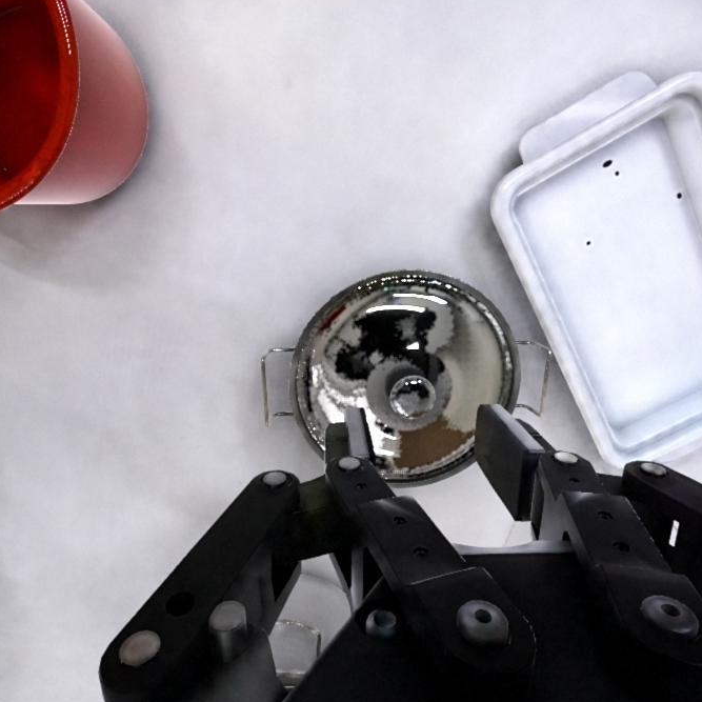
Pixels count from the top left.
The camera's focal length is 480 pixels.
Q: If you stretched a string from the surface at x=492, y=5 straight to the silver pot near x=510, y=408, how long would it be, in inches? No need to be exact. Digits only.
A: 7
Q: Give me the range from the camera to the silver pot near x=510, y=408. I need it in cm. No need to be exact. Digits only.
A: 21
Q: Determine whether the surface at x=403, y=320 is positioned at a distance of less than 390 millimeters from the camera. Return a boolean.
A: true
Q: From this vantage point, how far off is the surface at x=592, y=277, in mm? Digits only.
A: 237
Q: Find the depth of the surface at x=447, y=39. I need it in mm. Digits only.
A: 206
